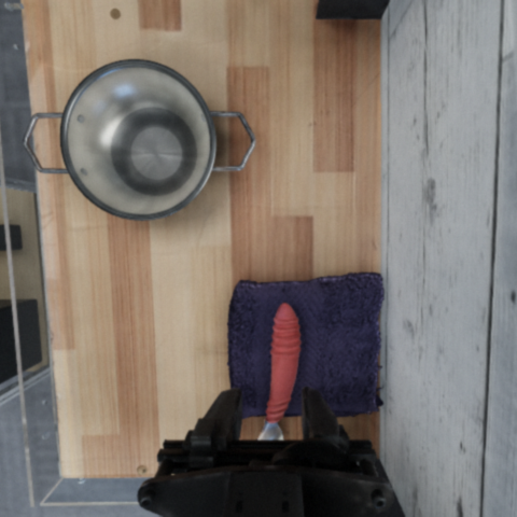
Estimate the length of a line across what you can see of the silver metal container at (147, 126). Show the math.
Real size ~ 9.7 cm
Endpoints: (98, 207), (179, 74)
Apparent size = sqrt((179 - 98)**2 + (207 - 74)**2) = 156 px
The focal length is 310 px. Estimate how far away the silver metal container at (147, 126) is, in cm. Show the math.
Distance = focal length * real size / apparent size = 310 * 9.7 / 156 = 19.3 cm
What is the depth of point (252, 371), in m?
0.222
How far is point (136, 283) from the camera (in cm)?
23.0
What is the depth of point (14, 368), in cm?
68.1
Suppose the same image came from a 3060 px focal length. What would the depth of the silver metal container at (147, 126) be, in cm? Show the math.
Distance = focal length * real size / apparent size = 3060 * 9.7 / 156 = 190.3 cm
